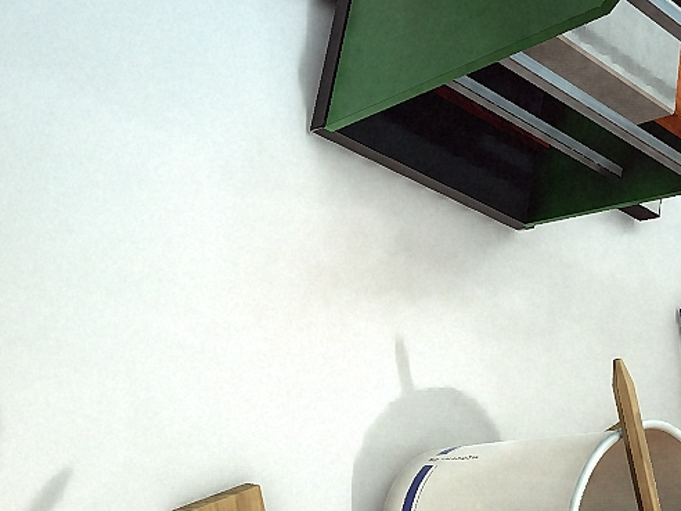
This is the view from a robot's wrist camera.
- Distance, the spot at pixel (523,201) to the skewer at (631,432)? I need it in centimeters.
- Around 12.5 centimeters, point to point.
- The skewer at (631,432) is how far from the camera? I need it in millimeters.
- It's 226 millimeters away.
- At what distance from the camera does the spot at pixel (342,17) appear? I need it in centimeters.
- Depth: 29.4 centimeters.
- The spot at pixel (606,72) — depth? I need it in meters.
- Roughly 0.242 meters.
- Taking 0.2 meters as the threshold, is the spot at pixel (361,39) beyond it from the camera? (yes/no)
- yes
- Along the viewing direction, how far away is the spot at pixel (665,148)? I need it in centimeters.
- Roughly 26.1 centimeters.
